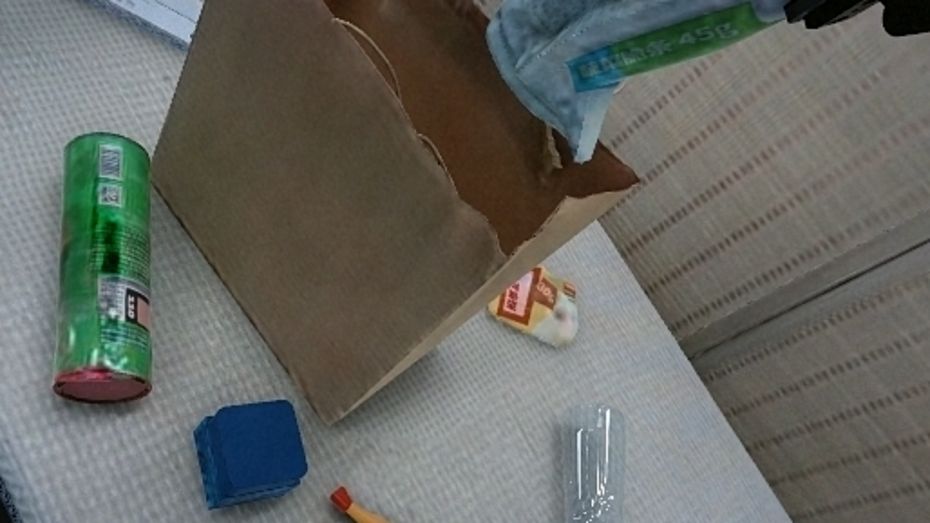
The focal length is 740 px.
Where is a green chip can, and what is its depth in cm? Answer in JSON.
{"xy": [104, 306], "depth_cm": 52.7}
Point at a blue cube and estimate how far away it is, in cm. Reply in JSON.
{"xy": [246, 442], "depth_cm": 54.2}
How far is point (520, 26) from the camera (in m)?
0.369
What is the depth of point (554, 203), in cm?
56.2
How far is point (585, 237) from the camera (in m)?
0.903
